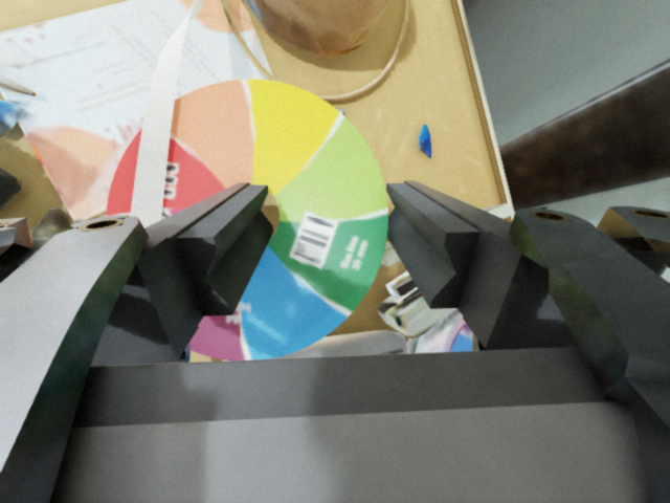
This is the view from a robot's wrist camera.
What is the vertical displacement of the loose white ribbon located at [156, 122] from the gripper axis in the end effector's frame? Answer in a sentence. The vertical component of the loose white ribbon located at [156, 122]'s offset from the gripper axis, in the wrist image, is 3.4 centimeters up.
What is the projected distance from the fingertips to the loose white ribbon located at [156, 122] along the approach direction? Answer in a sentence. Along where the gripper points, the separation between its tips and the loose white ribbon located at [156, 122] is 1.1 centimeters.
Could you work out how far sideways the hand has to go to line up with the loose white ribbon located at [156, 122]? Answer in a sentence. With respect to the gripper tips, the lateral displacement of the loose white ribbon located at [156, 122] is 7.0 centimeters left.
